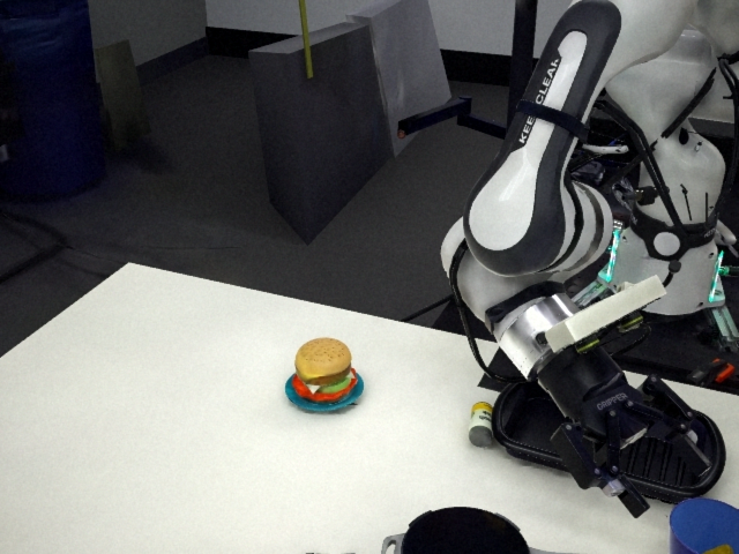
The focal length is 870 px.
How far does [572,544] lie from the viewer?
0.88 m

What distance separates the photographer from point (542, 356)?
2.801 ft

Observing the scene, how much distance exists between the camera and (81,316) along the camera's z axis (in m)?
1.25

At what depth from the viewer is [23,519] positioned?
90.6cm

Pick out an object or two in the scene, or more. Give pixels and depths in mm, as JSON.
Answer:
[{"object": "small can", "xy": [479, 410], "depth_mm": 1022}, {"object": "toy hamburger", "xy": [311, 354], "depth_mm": 1050}]

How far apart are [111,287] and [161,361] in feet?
0.74

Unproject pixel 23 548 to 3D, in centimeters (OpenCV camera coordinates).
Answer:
(-34.7, 27.3, 87.2)

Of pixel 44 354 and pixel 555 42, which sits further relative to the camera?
pixel 44 354

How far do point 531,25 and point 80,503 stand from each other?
0.97 metres

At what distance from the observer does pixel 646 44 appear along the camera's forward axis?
0.79 meters

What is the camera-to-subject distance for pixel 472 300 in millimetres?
911

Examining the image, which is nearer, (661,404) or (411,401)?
(661,404)

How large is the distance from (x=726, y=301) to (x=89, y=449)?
3.126 ft

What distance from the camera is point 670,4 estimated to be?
79.0cm

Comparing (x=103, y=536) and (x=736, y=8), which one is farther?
(x=736, y=8)

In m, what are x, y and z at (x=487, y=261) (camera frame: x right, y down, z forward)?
(0.110, -0.015, 0.812)

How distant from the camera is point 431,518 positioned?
80.8 centimetres

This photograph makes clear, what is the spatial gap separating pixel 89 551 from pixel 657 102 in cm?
87.0
